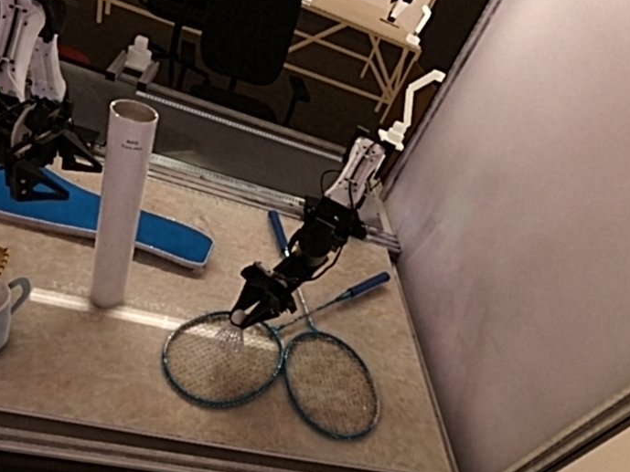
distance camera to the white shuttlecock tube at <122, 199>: 70.4 cm.
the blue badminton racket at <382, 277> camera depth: 120.6 cm.
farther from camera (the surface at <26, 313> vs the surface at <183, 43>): The surface at <183, 43>.
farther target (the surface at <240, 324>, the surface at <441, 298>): The surface at <441, 298>.
